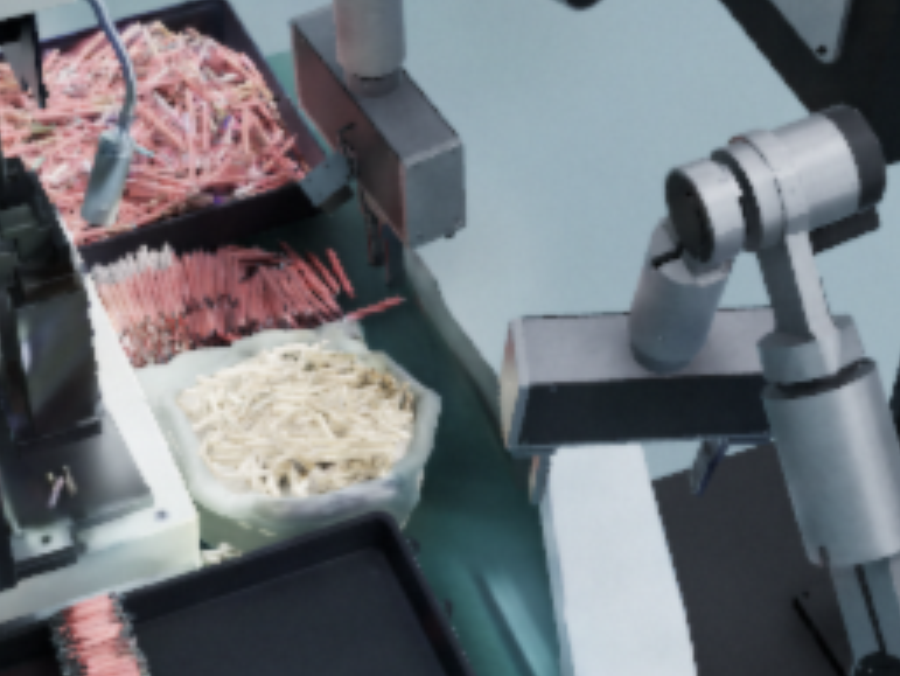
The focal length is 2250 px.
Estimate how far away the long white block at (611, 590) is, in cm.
139.0
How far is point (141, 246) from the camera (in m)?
1.58
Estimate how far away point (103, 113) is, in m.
1.68
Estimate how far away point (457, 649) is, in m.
1.34
